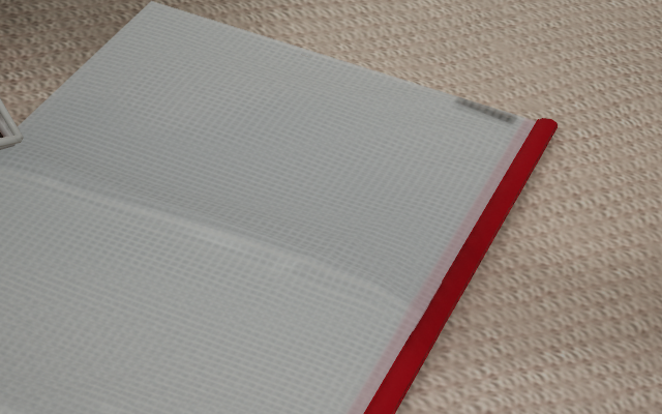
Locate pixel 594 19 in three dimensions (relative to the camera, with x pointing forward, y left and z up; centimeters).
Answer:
(104.2, -14.4, 10.3)

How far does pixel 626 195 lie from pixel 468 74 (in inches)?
4.85

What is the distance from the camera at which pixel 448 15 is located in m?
1.027

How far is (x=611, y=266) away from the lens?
0.849 meters

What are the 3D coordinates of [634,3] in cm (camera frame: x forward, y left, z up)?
(106.5, -17.0, 11.4)

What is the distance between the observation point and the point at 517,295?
2.697 ft

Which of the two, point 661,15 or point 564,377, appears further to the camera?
point 661,15

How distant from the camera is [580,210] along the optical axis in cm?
88.4

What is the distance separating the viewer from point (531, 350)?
0.791 metres

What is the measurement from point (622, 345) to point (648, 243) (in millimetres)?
81

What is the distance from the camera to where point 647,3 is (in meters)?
1.067

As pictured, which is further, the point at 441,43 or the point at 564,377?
the point at 441,43

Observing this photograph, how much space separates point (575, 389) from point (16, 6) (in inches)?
14.79

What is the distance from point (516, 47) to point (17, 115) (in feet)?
0.899

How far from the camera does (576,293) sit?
2.719 feet

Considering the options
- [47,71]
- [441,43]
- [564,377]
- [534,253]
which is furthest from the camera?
[441,43]

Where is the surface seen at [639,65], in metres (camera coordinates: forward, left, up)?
(1.004, -0.163, 0.075)

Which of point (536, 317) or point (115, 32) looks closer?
point (536, 317)

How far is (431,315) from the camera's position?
2.598ft

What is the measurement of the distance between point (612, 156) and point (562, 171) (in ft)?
0.105

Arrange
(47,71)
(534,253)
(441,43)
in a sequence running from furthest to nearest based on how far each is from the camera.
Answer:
1. (441,43)
2. (47,71)
3. (534,253)

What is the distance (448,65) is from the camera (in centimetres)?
98.3

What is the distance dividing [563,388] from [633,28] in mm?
325
